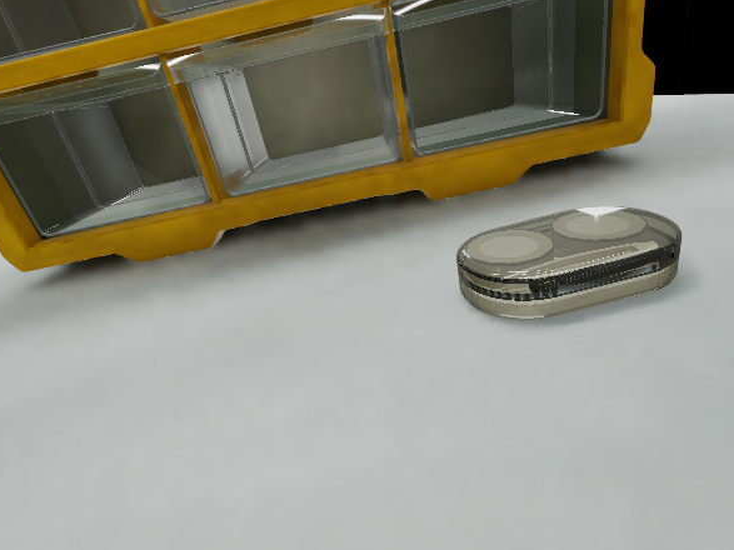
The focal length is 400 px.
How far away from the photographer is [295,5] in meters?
0.196

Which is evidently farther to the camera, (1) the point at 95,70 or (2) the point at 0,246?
(2) the point at 0,246

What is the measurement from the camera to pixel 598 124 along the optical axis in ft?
0.739

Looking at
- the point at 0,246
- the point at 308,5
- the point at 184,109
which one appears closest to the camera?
the point at 308,5

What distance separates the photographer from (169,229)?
0.239 metres

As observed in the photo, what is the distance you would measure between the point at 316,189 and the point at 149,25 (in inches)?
4.63

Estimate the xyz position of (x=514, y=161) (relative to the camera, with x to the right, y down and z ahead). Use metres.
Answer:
(0.086, -0.066, 0.229)

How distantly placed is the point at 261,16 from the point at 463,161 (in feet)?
0.430

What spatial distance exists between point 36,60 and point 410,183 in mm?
208

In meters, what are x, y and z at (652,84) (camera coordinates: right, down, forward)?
(0.155, -0.104, 0.213)

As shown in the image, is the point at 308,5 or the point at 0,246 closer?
the point at 308,5

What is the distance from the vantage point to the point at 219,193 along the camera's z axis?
24.3cm

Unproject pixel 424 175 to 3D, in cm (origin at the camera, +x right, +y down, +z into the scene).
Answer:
(3.4, -5.9, 23.1)

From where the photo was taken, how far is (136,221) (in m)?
0.243

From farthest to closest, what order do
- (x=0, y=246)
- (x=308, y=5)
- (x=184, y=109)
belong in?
(x=0, y=246) → (x=184, y=109) → (x=308, y=5)

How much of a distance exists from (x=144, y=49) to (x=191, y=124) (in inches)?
1.60

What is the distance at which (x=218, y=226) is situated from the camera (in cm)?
23.9

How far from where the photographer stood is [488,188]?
0.235 metres

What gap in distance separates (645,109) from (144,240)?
30.1 cm

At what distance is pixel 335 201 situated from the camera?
239mm

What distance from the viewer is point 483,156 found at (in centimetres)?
22.7

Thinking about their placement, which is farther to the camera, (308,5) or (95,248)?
(95,248)

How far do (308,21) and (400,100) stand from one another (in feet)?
0.206
